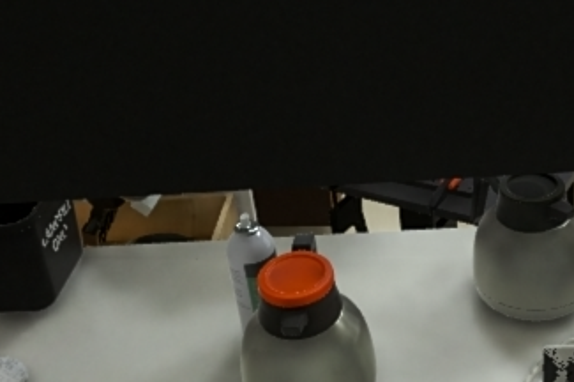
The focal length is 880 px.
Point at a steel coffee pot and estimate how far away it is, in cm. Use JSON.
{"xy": [329, 349], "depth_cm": 102.0}
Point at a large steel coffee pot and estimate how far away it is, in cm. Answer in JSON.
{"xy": [536, 246], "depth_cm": 115.8}
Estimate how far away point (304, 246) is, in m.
1.11
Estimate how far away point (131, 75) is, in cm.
60.4
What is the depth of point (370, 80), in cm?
60.0
